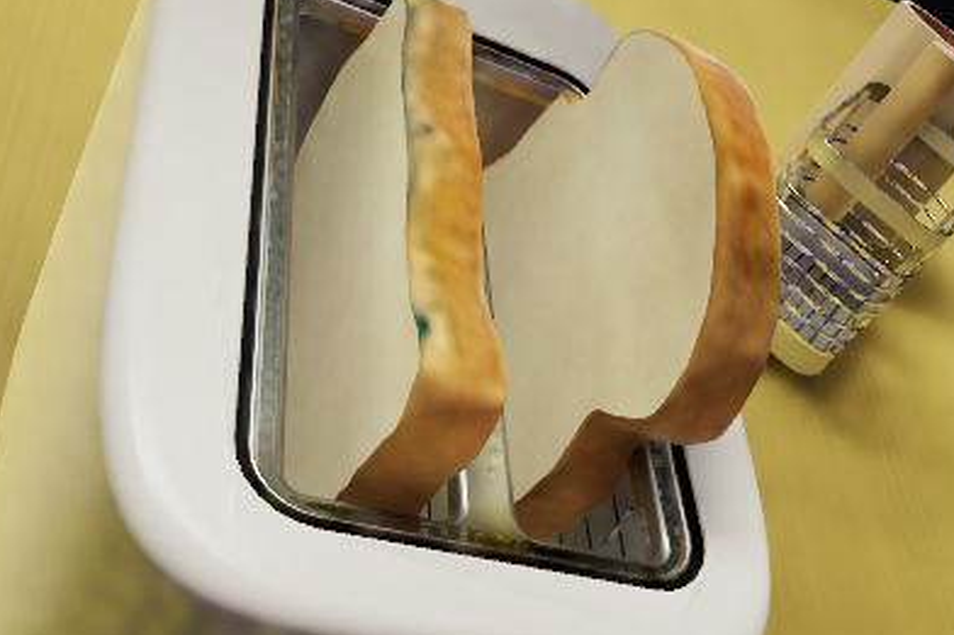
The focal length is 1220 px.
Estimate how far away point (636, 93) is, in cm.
26.0
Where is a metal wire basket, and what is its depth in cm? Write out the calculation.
Location: (821, 324)
Edge pixels: (781, 168), (904, 284)
Size in the image = √((904 - 781)² + (284 - 168)²) = 169 px
True size ≈ 7.6 cm
Depth = focal length × true size / size in the image = 1220 × 7.6 / 169 = 54.9 cm
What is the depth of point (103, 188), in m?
0.243
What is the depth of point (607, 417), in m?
0.232
